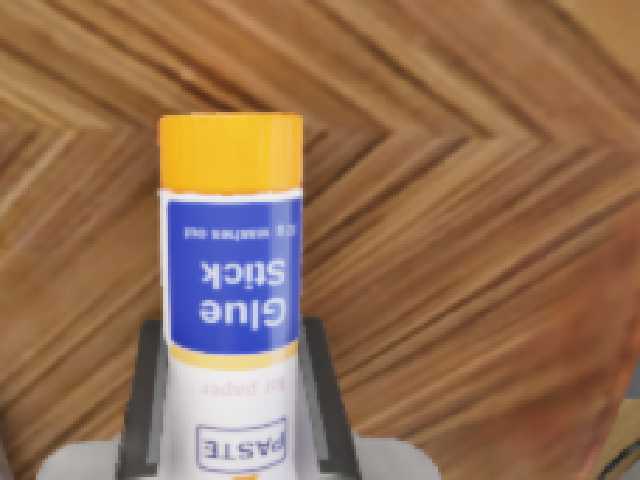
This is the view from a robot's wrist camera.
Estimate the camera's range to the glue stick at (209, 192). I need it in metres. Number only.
0.087
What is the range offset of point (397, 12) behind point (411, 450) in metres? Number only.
0.022
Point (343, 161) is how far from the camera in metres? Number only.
0.128
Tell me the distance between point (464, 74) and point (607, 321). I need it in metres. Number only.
0.091
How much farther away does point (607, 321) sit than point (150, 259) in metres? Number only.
0.039
